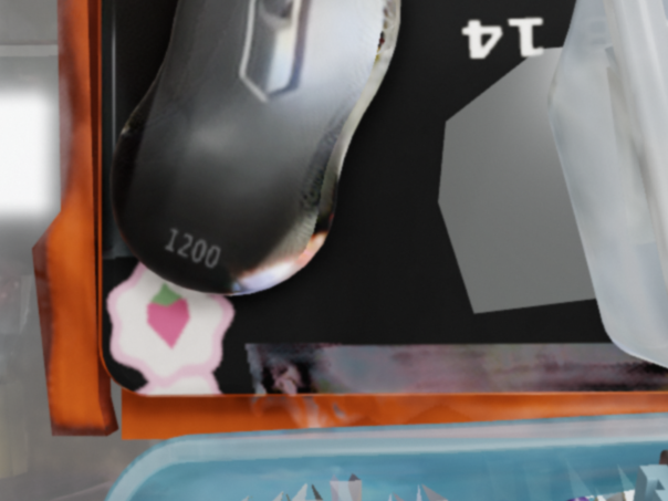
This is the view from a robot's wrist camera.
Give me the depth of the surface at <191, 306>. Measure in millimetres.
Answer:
269 mm
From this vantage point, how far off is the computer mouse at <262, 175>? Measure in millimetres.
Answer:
246 mm
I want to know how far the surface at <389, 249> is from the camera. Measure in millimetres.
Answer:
270 mm
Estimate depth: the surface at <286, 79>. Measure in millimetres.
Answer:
247 mm
